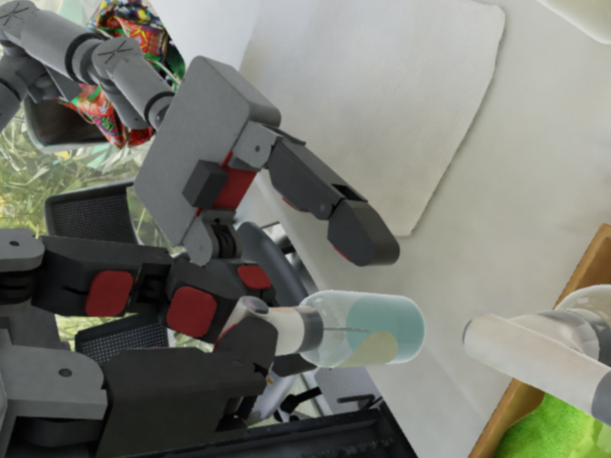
is the spray bottle at column 381, row 330 closer than 1 metre to the camera
Yep.

is the spot at column 431, row 76 closer than 0.8 metres to the camera
Yep.

is the spot at column 278, row 28 closer than 0.49 metres to the camera
Nope.

